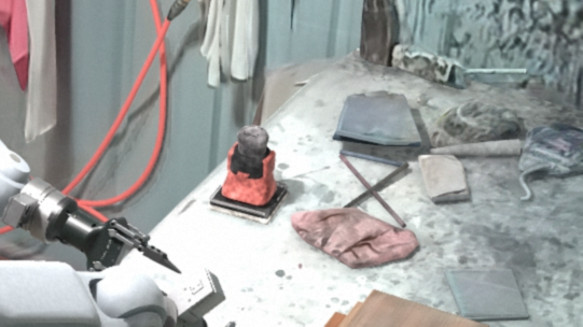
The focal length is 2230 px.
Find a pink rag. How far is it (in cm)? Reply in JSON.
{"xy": [331, 226], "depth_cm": 354.1}
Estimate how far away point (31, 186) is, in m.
3.160
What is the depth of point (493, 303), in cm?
341.9
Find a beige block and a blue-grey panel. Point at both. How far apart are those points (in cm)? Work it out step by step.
Beige block: pixel (434, 169), depth ~ 373.4 cm
Blue-grey panel: pixel (369, 121), depth ~ 378.7 cm
Difference across the image ~ 13.4 cm
Depth difference = 378.7 - 373.4 = 5.3 cm
Straight-line distance = sqrt(difference across the image**2 + depth difference**2) = sqrt(13.4**2 + 5.3**2) = 14.4 cm
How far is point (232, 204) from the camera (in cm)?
359.7
